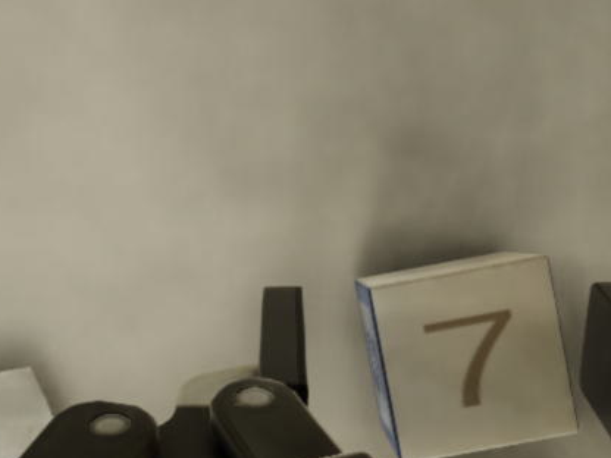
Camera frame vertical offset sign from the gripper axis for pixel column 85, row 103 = Up
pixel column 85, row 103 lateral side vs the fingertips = Left
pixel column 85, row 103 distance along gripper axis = 3 cm
